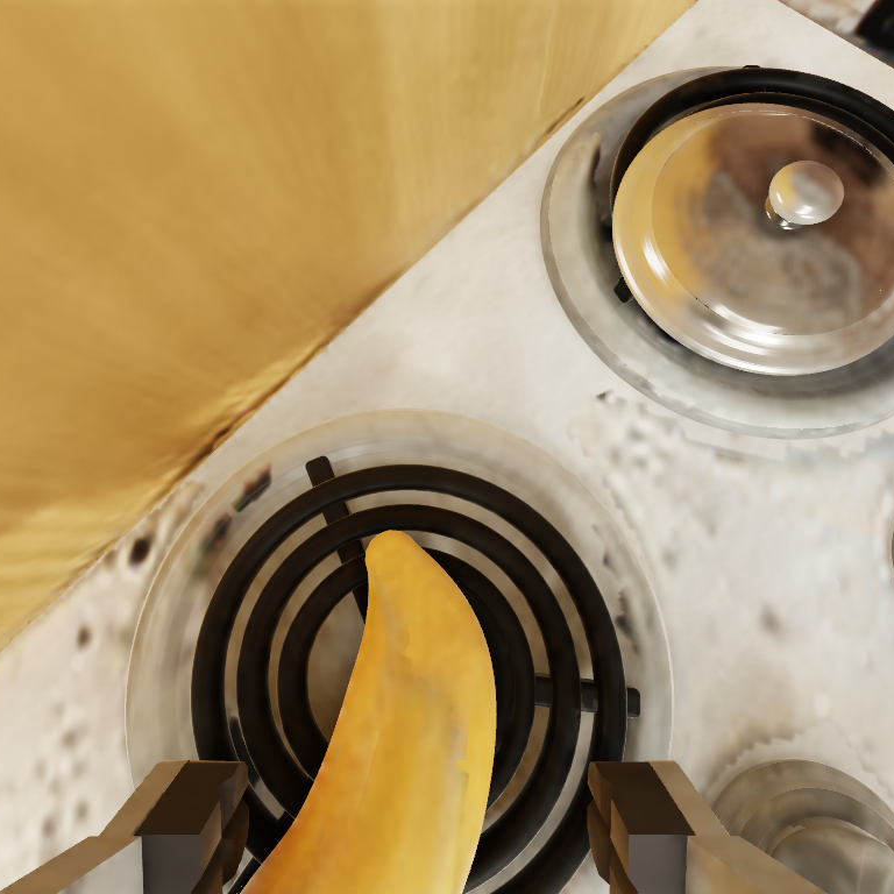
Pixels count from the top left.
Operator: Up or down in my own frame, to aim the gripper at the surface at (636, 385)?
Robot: up
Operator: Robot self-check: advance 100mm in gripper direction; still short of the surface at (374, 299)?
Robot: no
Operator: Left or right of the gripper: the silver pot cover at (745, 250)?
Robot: right
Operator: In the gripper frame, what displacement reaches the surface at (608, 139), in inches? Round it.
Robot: 2in to the right; 6in up; 3in forward
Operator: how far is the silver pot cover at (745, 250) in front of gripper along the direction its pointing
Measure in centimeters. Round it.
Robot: 4cm
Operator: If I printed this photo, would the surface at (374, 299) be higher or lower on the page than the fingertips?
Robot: higher
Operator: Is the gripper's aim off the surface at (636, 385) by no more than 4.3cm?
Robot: no
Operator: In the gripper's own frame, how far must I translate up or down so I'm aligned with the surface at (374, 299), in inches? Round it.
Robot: 4in up
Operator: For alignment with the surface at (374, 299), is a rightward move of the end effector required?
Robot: no
